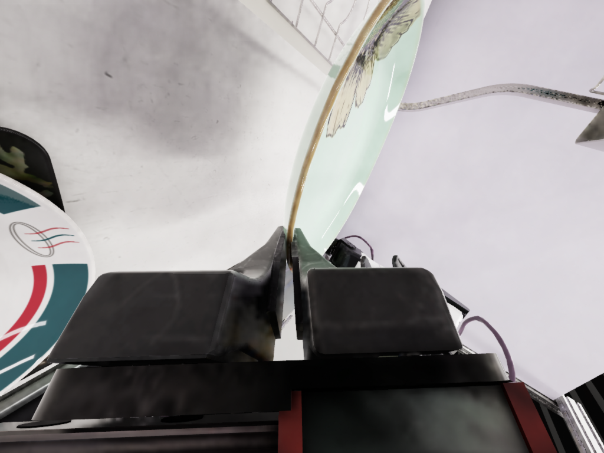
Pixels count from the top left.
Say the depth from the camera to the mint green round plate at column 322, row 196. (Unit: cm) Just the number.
18.9
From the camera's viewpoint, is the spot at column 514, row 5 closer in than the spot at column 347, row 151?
no
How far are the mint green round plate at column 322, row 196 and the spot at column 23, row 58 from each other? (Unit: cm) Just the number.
19.5
